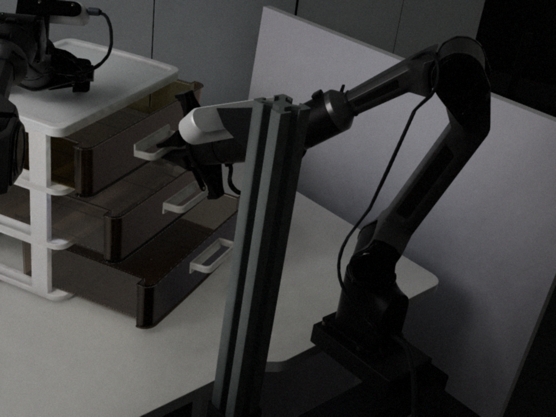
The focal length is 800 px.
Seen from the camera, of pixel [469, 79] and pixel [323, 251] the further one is pixel [323, 251].
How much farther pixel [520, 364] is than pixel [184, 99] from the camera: 1.2 ft.
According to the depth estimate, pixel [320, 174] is 5.7 ft from the camera.
